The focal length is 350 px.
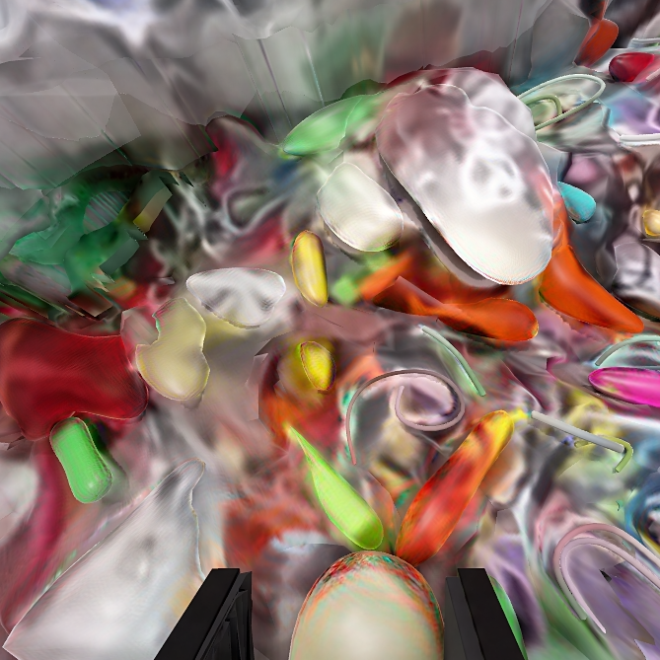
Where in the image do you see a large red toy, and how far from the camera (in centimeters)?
(70, 377), 21.6 centimeters

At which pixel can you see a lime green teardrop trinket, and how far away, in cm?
[360, 516], 10.8 cm

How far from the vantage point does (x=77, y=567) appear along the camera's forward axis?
0.15 metres

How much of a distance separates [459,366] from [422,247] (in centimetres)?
4.8

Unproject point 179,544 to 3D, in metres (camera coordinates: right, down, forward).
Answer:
(-0.061, 0.092, 0.160)

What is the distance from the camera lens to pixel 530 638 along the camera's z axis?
82 millimetres

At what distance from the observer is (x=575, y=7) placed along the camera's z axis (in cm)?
14.1

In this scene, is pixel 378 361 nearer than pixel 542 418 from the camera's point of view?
No

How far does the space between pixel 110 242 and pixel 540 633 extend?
0.27 meters

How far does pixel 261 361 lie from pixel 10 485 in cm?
16.9

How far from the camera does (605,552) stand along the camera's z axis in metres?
0.10

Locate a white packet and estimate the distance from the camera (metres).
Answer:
(165, 572), 0.152 metres

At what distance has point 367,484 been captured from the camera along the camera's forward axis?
0.401 ft

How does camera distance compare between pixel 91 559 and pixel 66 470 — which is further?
pixel 66 470

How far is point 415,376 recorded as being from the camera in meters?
0.13

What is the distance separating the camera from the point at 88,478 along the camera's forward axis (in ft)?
0.61

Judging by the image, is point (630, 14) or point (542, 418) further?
point (630, 14)

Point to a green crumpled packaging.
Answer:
(120, 235)

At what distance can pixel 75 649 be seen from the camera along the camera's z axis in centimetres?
13.5

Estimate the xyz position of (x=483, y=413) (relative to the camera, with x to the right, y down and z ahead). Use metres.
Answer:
(0.057, 0.030, 0.118)

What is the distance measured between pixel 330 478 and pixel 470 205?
0.11m
